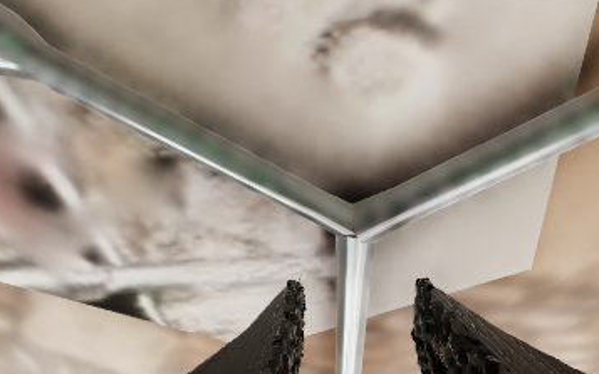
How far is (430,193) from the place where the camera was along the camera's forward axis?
90mm

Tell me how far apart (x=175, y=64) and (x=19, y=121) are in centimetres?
5.0

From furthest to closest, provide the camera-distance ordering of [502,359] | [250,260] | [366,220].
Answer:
[250,260] > [366,220] > [502,359]

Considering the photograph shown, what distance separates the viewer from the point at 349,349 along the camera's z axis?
0.12 meters

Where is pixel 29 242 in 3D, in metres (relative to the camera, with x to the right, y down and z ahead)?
(-0.092, 0.021, 0.126)

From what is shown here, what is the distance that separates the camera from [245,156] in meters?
0.09

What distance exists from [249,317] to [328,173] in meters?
0.07

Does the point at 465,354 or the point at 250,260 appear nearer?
the point at 465,354

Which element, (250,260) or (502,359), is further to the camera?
(250,260)

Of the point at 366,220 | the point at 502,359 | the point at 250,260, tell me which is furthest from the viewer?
the point at 250,260

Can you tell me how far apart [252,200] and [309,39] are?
0.05 meters

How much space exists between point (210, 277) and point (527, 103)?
11.5cm

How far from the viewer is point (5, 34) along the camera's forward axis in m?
0.09

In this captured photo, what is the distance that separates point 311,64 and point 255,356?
72 millimetres

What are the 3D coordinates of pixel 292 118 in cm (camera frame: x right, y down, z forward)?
(-0.1, -1.8, 10.1)

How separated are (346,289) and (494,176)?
5.4 centimetres

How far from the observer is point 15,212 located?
4.79 inches

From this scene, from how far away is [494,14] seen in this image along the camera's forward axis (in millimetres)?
86

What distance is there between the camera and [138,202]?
0.12 meters

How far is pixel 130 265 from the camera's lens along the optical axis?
0.13 metres

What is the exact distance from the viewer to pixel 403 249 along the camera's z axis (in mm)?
115

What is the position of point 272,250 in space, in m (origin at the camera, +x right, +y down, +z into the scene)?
(-0.008, 0.024, 0.119)

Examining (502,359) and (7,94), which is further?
(7,94)
